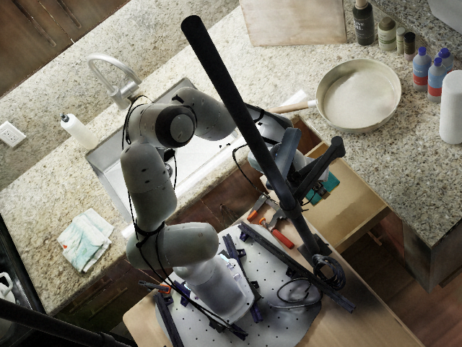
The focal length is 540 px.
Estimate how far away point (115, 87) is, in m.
2.118
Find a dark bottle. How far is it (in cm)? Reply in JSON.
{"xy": [366, 25], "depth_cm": 187.9}
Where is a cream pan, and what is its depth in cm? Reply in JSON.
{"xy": [377, 97], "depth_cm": 186.0}
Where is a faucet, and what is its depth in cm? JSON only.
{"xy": [106, 57], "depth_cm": 184.8}
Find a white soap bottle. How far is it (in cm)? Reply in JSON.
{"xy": [80, 136], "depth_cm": 206.6}
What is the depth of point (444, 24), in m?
1.776
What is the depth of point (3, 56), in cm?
147.9
